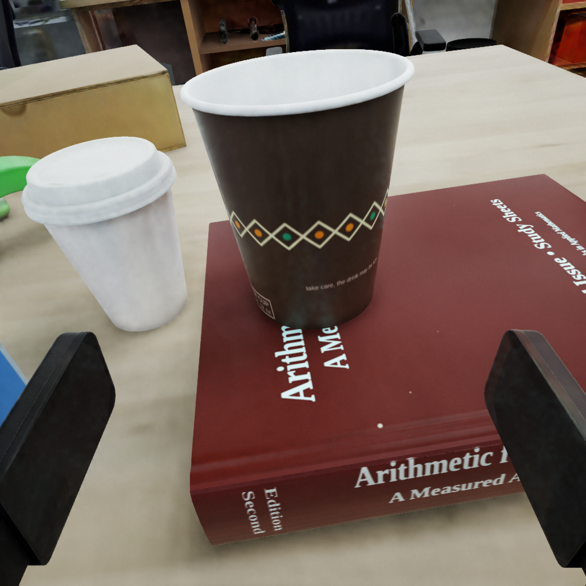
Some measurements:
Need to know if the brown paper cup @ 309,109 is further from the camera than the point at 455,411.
no
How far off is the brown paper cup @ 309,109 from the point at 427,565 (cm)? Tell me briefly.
About 16.7 cm, straight-line.
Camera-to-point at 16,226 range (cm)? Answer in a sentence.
The point at 16,226 sits about 41.5 cm away.
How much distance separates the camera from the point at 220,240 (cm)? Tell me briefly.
Estimated at 28.6 cm.
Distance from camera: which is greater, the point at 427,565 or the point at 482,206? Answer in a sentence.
I think the point at 482,206.
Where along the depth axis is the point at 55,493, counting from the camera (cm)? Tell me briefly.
7.6 cm, roughly.
